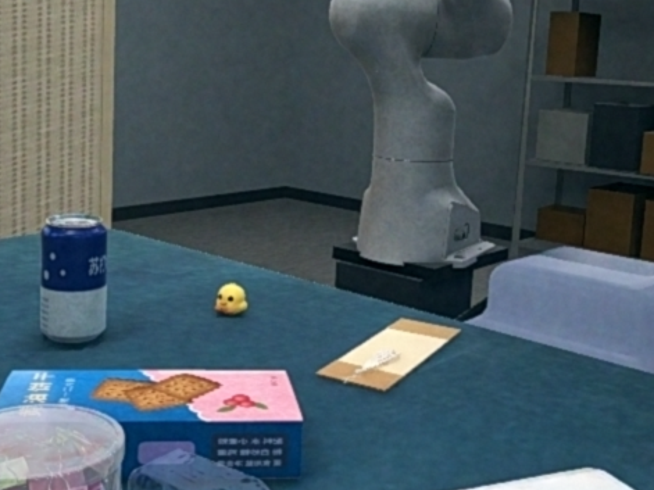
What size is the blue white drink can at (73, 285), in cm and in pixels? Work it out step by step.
Actual size ~ 12.9 cm
Edge pixels: (73, 213), (73, 342)
Apparent size = 342 - 213 = 129 px
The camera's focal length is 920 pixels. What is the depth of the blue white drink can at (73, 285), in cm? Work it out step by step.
Distance = focal length * actual size / apparent size = 920 * 12.9 / 129 = 92.0 cm
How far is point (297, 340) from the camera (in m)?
0.942
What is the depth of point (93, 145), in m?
2.043
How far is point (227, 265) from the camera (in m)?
1.243
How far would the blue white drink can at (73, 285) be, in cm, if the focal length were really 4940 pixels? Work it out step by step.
Distance = focal length * actual size / apparent size = 4940 * 12.9 / 129 = 494.0 cm
